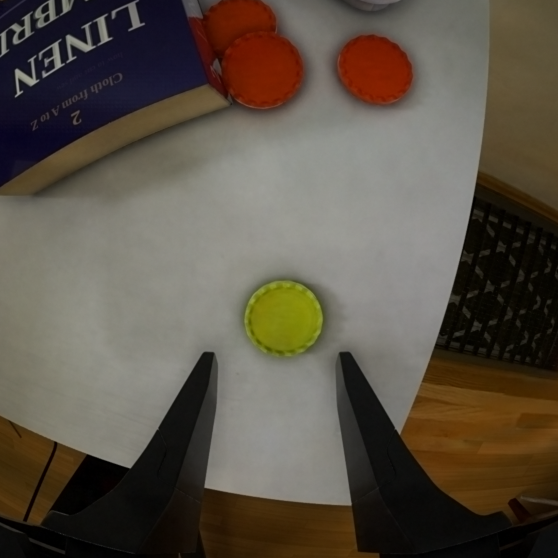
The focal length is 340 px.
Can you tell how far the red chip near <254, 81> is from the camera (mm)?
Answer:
~118 mm
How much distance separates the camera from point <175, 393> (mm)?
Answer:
~151 mm
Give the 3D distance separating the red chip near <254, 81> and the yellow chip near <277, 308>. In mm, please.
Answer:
~91 mm
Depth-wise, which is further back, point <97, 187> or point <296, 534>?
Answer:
Point <296, 534>
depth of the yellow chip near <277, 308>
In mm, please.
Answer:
~139 mm
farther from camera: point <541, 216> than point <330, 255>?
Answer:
Yes
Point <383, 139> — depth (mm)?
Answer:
~130 mm
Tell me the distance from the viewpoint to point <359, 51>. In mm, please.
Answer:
~118 mm
